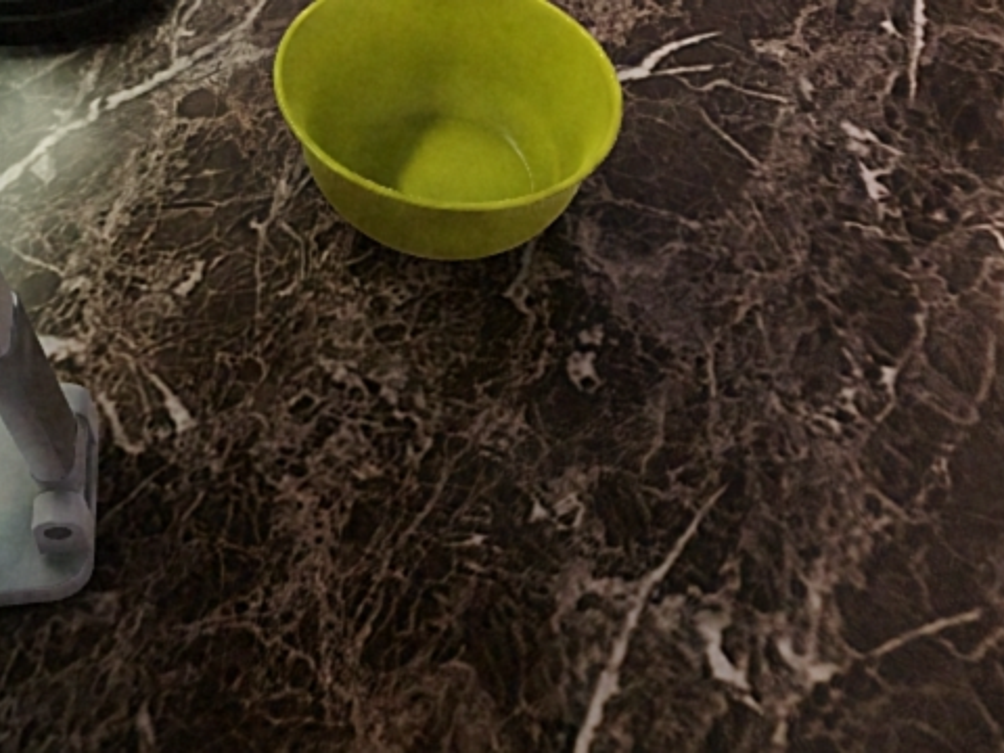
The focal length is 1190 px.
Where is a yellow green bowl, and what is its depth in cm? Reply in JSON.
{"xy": [544, 109], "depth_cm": 43.8}
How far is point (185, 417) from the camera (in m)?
0.36
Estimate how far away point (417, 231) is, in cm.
37.6
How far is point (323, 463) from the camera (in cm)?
35.9
